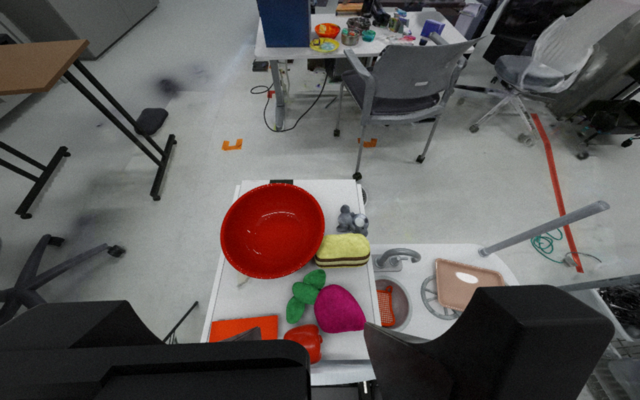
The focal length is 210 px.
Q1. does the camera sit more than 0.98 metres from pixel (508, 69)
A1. Yes

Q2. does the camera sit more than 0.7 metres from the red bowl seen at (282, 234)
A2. No

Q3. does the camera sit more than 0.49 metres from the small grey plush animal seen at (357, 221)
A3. No

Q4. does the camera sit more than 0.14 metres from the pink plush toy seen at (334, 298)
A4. Yes

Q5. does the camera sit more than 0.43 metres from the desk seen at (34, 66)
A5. Yes

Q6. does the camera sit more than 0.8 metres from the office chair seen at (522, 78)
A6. Yes

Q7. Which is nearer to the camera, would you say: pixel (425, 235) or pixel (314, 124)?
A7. pixel (425, 235)

